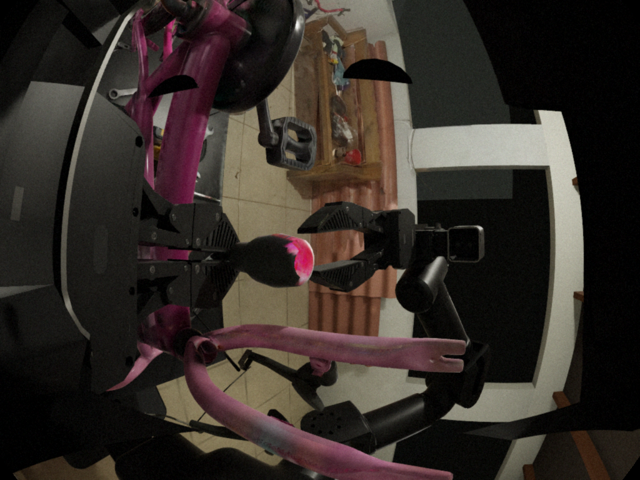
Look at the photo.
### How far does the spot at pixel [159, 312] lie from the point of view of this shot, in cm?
25.2 cm

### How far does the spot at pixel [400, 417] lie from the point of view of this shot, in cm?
40.9 cm

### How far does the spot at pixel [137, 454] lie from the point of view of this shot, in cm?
29.2 cm

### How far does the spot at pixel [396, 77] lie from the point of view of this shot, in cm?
1.8 cm

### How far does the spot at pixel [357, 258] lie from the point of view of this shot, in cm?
31.2 cm

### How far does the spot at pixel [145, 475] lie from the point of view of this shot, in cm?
24.7 cm

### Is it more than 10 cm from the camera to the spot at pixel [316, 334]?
yes

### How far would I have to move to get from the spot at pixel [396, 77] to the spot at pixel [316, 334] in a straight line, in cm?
23.8 cm

